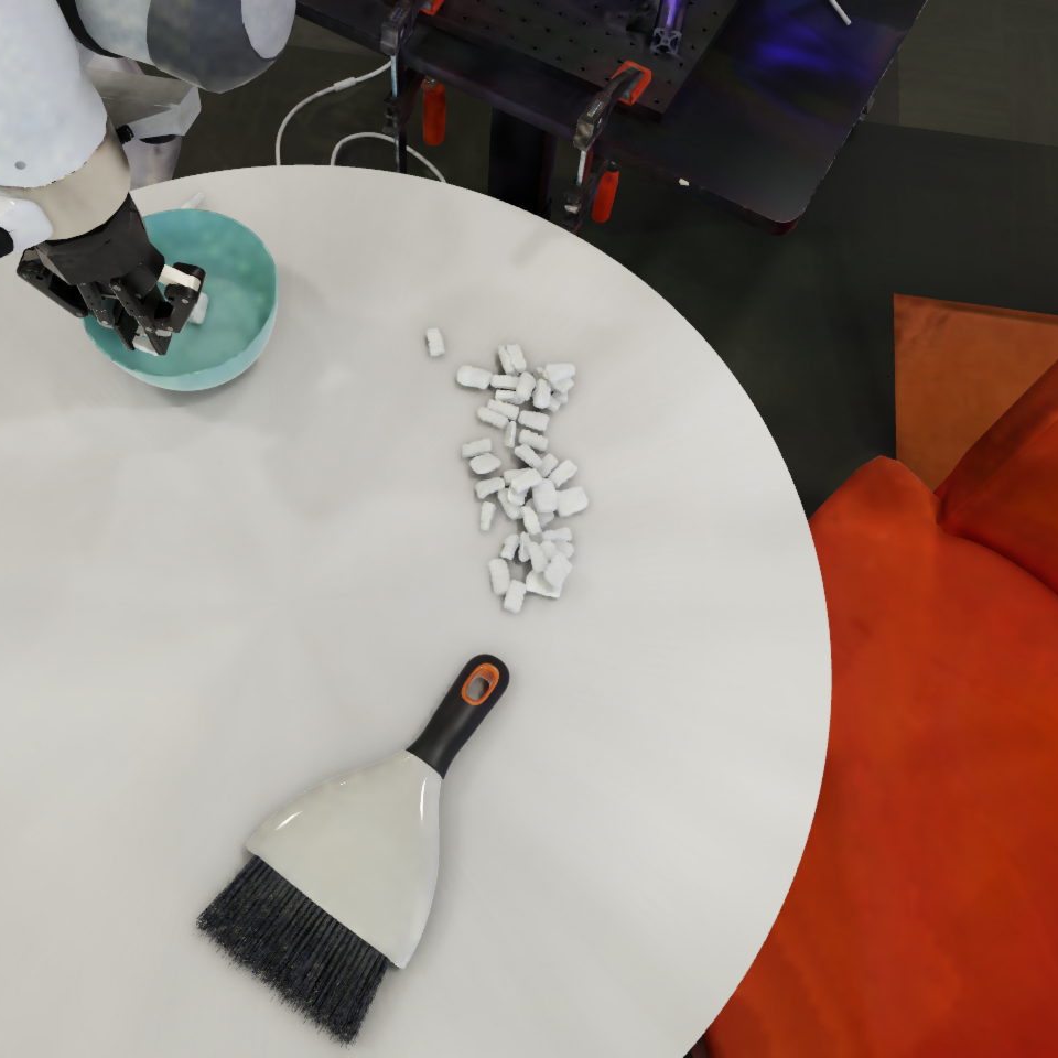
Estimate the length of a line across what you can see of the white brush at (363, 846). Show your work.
Real size ~ 28.8 cm
Opposite edges: (270, 989), (490, 654)
Apparent size = sqrt((490 - 270)**2 + (989 - 654)**2) = 401 px
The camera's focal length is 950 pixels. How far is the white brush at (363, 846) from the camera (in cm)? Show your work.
Distance = focal length * real size / apparent size = 950 * 28.8 / 401 = 68.2 cm
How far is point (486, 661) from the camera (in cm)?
75.4
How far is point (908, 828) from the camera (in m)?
1.046
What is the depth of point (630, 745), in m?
0.755
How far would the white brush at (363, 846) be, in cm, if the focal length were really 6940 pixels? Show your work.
Distance = focal length * real size / apparent size = 6940 * 28.8 / 401 = 498.4 cm
